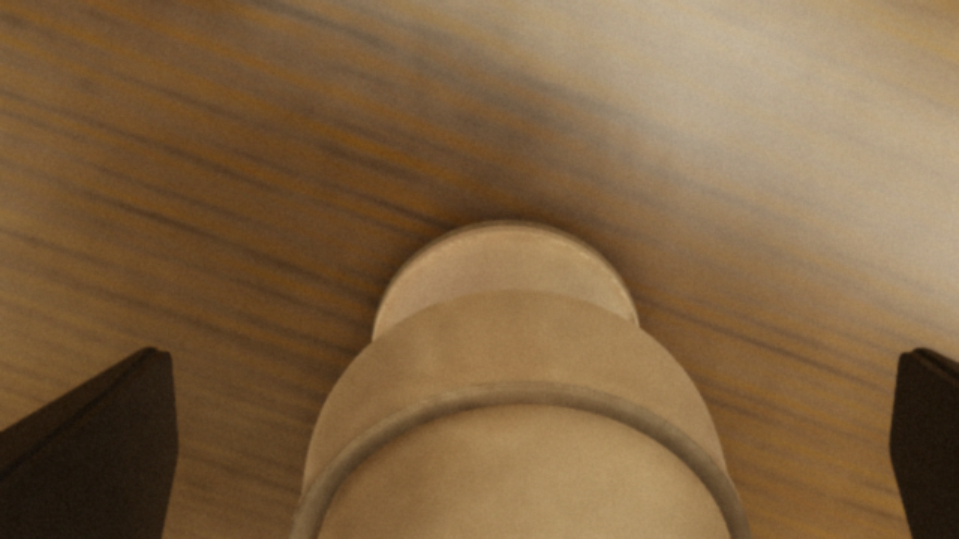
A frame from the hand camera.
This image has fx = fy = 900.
<question>If the gripper were to line up with the point at [899, 241], would it shift left or right? Tell me briefly.</question>
<answer>Going by the photo, right.</answer>
<question>Straight-line distance, gripper fingertips to the point at [800, 193]? Answer in a sentence.</question>
<answer>I estimate 63 millimetres.</answer>
<question>Is the point at [579, 92] within a radius of 40 millimetres around the gripper fingertips? (yes/no)</question>
<answer>no</answer>
<question>how much further does the gripper need to advance to be level with the point at [899, 241]
Answer in a sentence.</question>
<answer>That'd be 45 millimetres.</answer>
